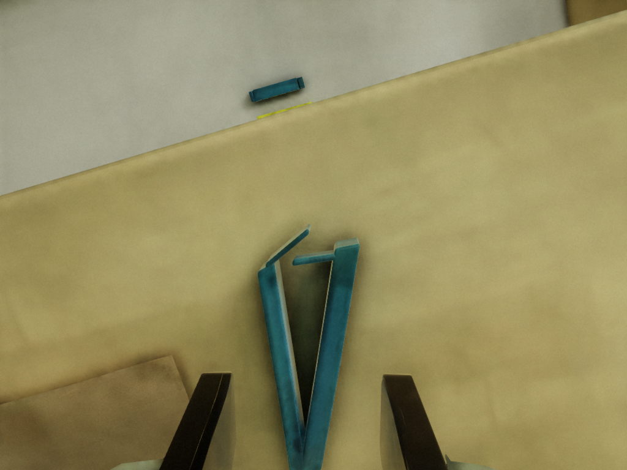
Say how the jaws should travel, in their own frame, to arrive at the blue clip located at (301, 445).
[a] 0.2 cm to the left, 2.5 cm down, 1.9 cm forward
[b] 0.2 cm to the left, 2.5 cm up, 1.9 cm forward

[a] 0.2 cm to the left, 2.5 cm down, 1.9 cm forward

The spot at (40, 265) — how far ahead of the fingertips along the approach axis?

3.1 cm

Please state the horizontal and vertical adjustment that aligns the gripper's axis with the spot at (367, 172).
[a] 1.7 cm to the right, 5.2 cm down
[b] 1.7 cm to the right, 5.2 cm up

[b] 1.7 cm to the right, 5.2 cm up

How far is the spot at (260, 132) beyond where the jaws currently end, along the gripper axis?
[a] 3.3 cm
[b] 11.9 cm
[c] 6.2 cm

[a] 3.3 cm

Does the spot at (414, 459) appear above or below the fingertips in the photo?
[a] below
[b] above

[a] below

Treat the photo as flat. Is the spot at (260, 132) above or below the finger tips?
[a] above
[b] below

[a] above

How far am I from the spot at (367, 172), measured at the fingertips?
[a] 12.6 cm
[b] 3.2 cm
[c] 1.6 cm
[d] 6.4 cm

[d] 6.4 cm

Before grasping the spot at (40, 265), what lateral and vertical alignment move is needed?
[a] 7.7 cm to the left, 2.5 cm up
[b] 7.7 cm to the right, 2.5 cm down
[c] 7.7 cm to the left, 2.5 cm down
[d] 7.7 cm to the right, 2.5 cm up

[a] 7.7 cm to the left, 2.5 cm up

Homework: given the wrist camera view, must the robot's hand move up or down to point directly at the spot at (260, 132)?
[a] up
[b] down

[a] up

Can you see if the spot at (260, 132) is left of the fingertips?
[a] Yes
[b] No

[a] Yes

